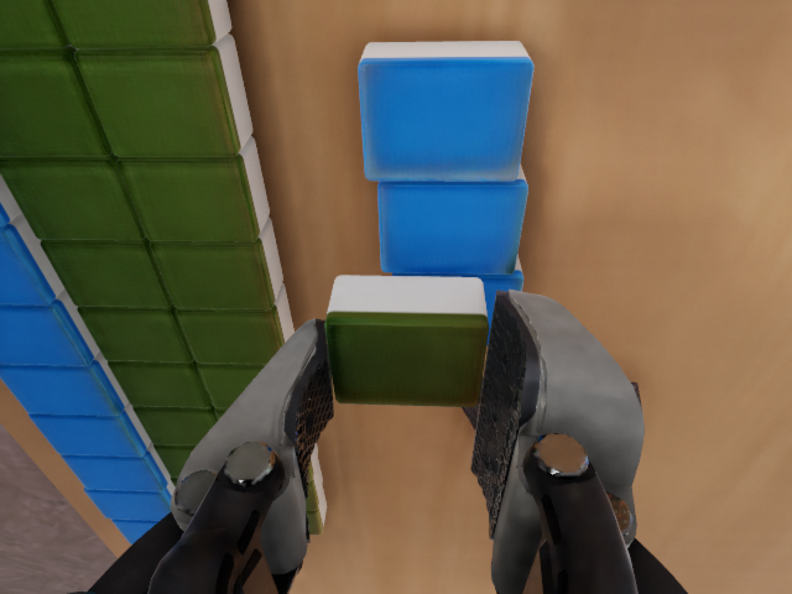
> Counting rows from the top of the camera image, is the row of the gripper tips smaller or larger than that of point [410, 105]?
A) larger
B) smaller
A
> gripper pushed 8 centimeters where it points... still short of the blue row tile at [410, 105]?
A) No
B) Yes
A
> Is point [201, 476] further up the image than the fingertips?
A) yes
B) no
B
